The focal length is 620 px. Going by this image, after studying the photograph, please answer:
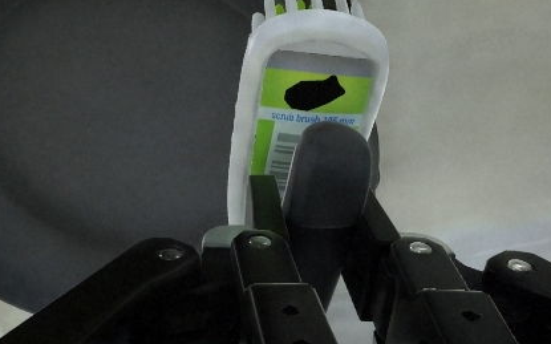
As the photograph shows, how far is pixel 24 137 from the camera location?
11.22 inches

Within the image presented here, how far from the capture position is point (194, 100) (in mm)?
279

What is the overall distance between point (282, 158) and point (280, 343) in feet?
0.317

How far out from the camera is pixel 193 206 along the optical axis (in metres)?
0.321

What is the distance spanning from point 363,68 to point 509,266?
0.211ft

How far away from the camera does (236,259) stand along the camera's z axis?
0.119m

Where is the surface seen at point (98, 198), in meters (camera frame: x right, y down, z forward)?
(-0.091, 0.014, 0.313)

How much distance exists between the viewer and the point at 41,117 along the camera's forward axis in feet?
0.915

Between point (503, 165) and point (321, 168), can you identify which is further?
point (503, 165)

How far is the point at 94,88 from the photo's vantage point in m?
0.271

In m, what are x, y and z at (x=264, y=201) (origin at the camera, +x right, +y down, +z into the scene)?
(-0.003, 0.007, 0.152)

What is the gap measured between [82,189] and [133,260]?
0.206m

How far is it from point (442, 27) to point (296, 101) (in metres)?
0.175

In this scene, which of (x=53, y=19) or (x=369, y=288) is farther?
(x=53, y=19)

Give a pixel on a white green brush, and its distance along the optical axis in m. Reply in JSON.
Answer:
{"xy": [296, 77], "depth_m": 0.165}

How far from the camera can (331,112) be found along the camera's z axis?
17.3 cm

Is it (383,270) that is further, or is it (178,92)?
(178,92)

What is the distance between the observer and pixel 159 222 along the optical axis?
0.326 metres
